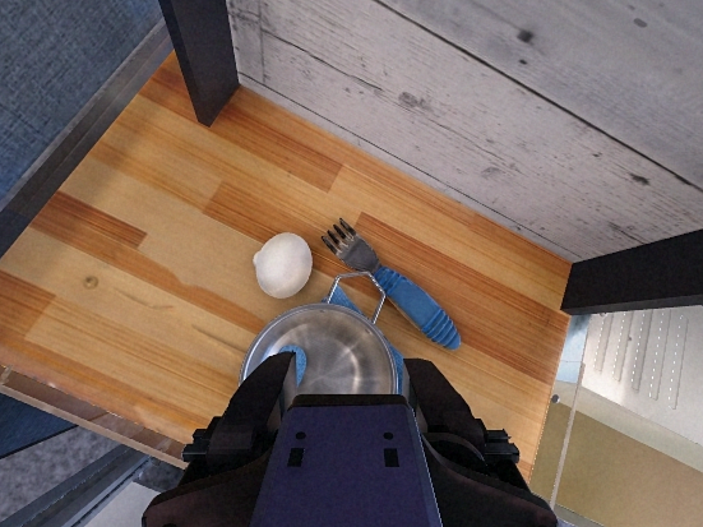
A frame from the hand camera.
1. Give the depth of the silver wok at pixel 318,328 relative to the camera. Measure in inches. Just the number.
9.4
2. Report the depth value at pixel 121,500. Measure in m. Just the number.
0.475
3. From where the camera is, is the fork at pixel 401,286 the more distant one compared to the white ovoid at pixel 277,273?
Yes.
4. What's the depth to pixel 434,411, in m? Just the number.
0.104
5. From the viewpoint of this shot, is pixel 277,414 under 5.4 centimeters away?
No.
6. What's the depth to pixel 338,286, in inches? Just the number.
10.0
